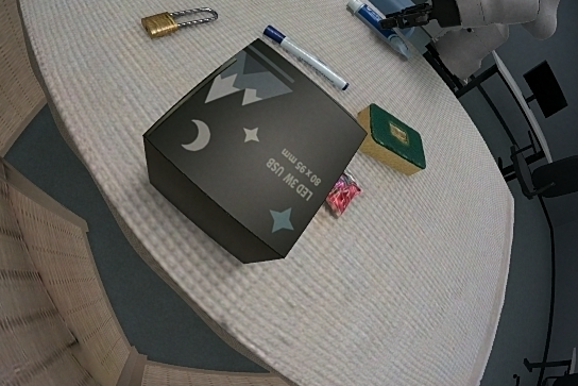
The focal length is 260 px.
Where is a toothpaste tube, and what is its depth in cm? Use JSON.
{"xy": [392, 35], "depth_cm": 47.0}
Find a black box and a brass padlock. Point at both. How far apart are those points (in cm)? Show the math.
Black box: at (242, 130), depth ≈ 14.5 cm
Brass padlock: at (162, 20), depth ≈ 24.7 cm
Difference across the image ≈ 20.2 cm
Depth difference = 24.7 − 14.5 = 10.2 cm
Distance = √(difference across the image² + depth difference²) = √(20.2² + 10.2²) = 22.6 cm
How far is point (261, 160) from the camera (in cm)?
14.5
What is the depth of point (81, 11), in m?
0.21
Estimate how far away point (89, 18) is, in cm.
21.6
